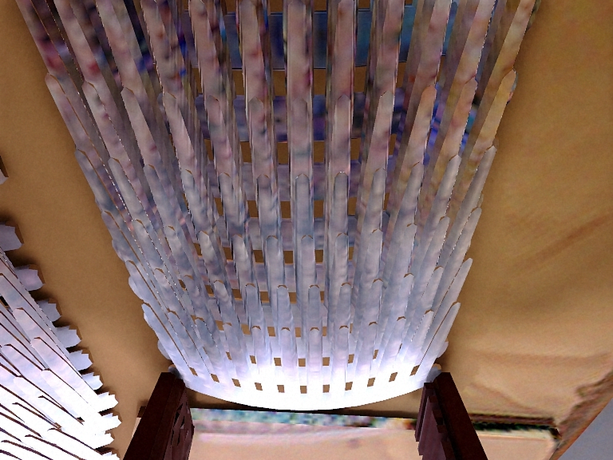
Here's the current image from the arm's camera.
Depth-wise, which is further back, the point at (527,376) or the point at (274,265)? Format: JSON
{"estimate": "point at (527,376)"}
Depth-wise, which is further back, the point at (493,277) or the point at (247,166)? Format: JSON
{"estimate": "point at (493,277)"}
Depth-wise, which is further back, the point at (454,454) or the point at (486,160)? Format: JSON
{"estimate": "point at (454,454)"}
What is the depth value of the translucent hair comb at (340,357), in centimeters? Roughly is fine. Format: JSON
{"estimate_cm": 9}
